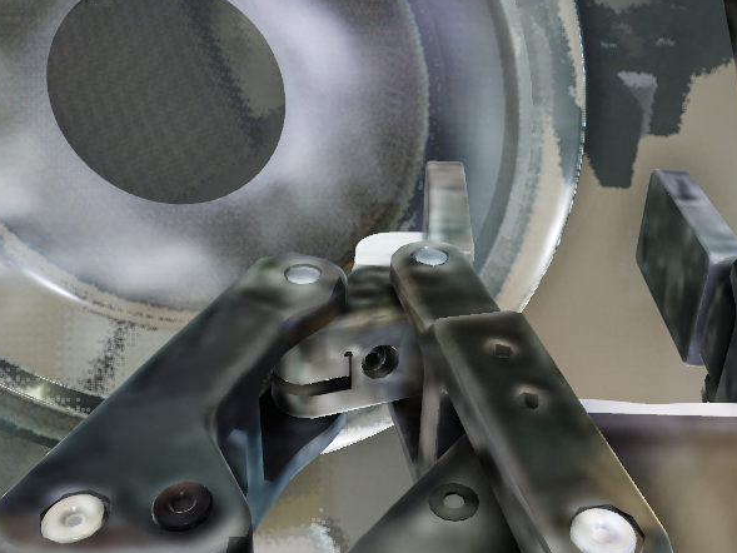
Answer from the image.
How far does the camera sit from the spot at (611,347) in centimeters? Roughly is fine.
21 centimetres
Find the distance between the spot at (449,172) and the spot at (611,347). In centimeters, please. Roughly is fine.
7 centimetres
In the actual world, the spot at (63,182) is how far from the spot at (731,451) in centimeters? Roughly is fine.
18 centimetres
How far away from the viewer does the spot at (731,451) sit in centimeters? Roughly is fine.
9 centimetres
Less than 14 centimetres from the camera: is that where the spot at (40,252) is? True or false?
false
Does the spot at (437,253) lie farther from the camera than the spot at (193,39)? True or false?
false
